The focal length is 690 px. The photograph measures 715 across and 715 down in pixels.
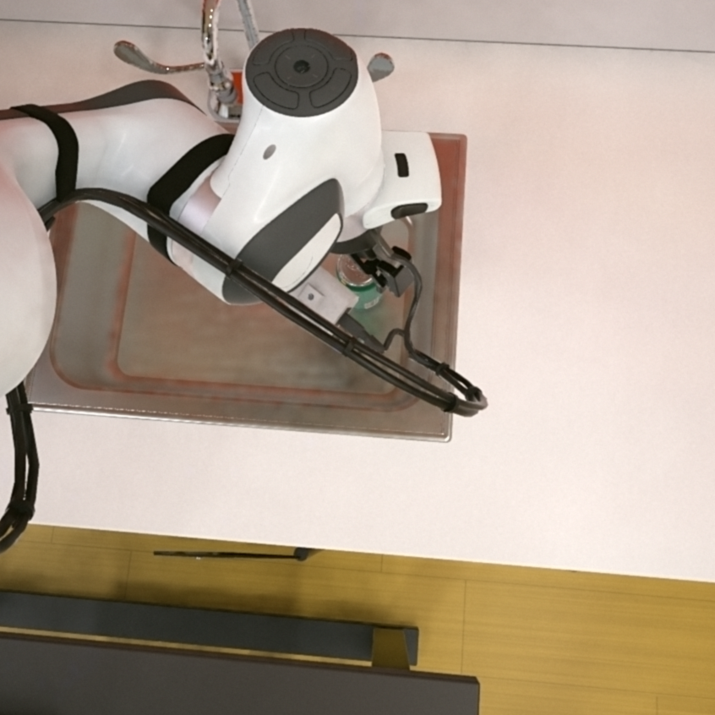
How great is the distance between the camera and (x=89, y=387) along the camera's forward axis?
77.1 centimetres

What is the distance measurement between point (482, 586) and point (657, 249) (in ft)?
2.858

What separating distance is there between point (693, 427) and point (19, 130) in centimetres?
68.2

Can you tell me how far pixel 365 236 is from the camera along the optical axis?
1.990ft

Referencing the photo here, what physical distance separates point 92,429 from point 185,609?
77.2cm

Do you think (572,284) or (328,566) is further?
(328,566)

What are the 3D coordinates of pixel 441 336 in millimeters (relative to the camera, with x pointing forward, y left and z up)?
(768, -93, 23)

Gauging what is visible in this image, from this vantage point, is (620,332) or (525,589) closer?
(620,332)

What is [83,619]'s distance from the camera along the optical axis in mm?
1405

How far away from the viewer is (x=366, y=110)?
0.438 m

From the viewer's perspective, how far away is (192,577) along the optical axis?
1.443m

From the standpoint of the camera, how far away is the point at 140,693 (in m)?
0.707

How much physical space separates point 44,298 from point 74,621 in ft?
4.347

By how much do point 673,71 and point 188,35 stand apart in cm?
58.8

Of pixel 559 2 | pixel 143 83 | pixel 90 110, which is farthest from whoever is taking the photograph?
pixel 559 2

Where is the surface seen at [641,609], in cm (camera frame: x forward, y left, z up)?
(140.1, -57.2, -50.8)

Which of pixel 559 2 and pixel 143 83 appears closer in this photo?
pixel 143 83

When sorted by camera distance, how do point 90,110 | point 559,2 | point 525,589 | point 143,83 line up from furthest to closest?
point 525,589, point 559,2, point 143,83, point 90,110

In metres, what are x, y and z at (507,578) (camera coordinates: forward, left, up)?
(1.422, -0.307, -0.452)

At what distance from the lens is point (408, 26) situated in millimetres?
829

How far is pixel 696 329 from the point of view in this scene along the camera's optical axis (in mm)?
763

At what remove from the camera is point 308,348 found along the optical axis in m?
0.882

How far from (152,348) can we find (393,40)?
19.13 inches
